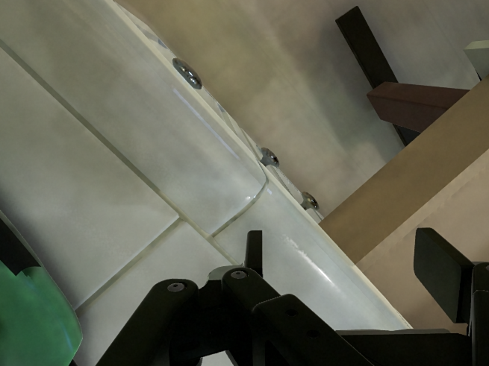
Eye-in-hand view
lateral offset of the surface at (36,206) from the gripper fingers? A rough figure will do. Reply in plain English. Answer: Roughly 14 centimeters left.
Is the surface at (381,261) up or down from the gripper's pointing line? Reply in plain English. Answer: Move down.
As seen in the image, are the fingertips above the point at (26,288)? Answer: Yes.
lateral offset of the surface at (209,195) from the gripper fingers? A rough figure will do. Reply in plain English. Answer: Roughly 6 centimeters left.
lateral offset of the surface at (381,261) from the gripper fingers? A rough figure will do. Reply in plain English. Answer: Roughly 10 centimeters right.
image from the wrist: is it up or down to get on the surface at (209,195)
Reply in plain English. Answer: Up from the camera's view.
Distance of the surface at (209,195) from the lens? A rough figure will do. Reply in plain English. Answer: Estimated at 18 centimeters.
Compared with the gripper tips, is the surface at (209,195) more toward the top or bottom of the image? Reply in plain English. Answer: The surface at (209,195) is closer to the top edge than the gripper tips.
